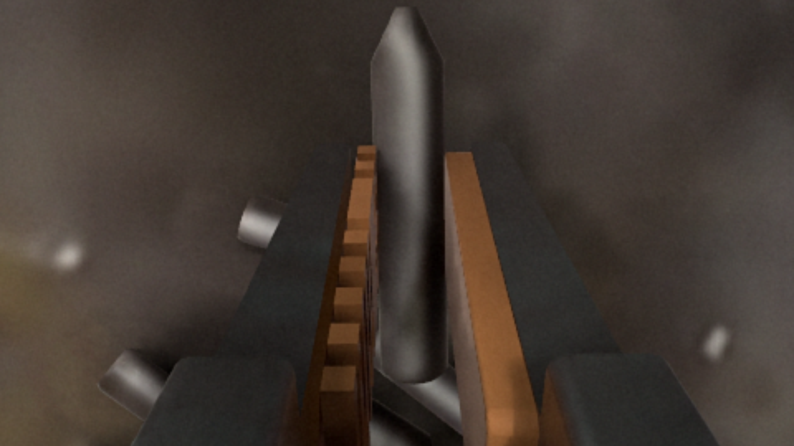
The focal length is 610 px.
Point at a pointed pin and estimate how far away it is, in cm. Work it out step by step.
Position in the image: (414, 281)
Endpoints: (406, 6), (412, 384)
Span in pixels = sqrt((412 - 406)^2 + (384 - 6)^2) = 378 px
Actual span ≈ 4.3 cm
Depth = focal length * actual span / span in pixels = 610 * 4.3 / 378 = 6.9 cm
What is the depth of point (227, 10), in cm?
10.4
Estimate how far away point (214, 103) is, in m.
0.106
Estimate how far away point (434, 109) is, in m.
0.067
